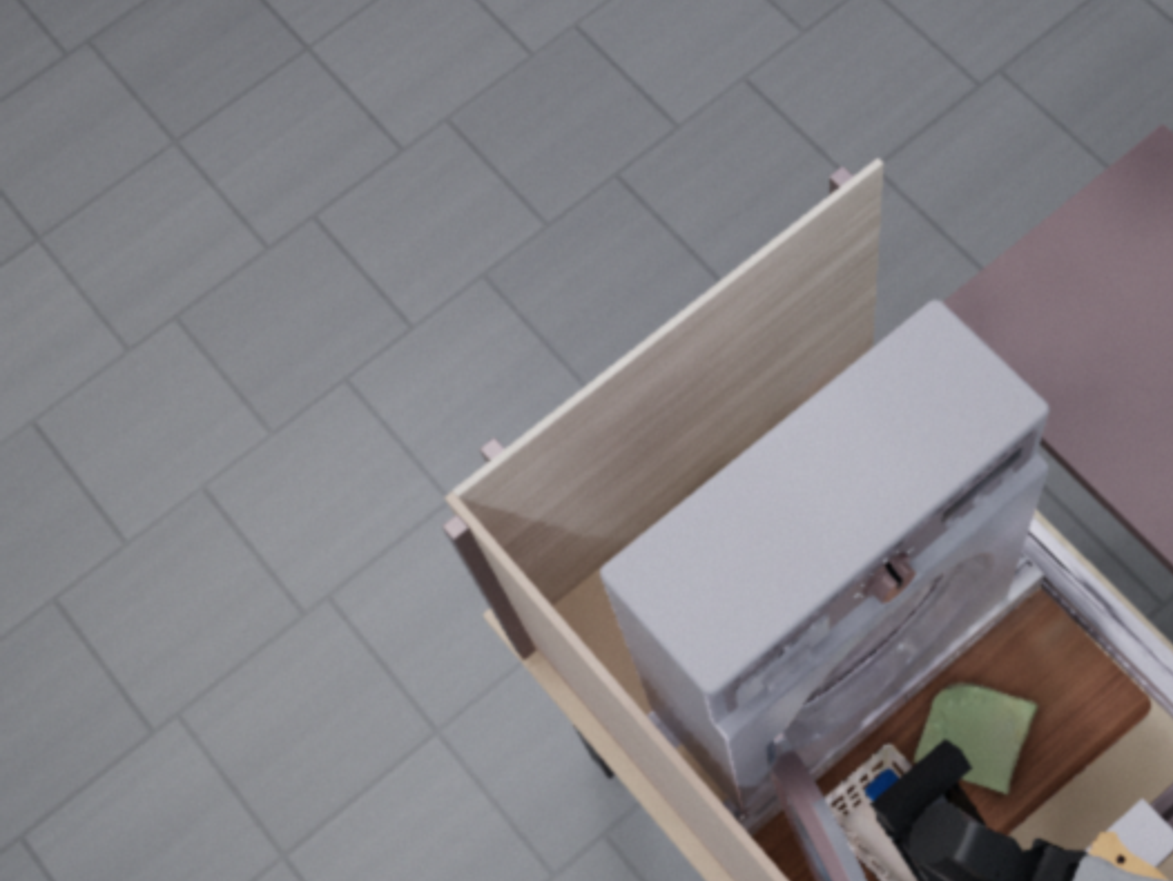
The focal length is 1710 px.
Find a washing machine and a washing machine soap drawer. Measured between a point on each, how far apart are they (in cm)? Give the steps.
Washing machine: pixel (935, 398), depth ≈ 143.3 cm
Washing machine soap drawer: pixel (803, 650), depth ≈ 141.6 cm
Offset in the image plane ≈ 23.7 cm
Depth offset = 143.3 − 141.6 = 1.7 cm
Straight-line distance = √(offset in the image plane² + depth offset²) = √(23.7² + 1.7²) = 23.8 cm
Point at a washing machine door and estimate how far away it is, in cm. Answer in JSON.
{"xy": [819, 839], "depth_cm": 145.6}
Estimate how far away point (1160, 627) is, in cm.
274.0
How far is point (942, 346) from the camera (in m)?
1.449
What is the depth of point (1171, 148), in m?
2.201
